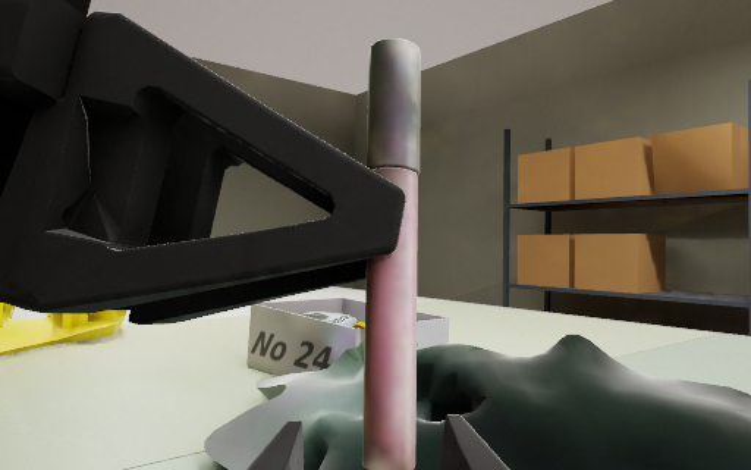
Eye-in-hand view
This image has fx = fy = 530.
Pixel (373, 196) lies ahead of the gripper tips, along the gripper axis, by 2.7 centimetres.
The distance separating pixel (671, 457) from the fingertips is 44.8 centimetres.
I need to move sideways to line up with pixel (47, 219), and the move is 6.7 centimetres to the left.
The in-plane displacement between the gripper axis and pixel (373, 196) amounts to 0.0 centimetres to the right and 4.5 centimetres up.
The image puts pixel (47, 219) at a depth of 11.0 centimetres.
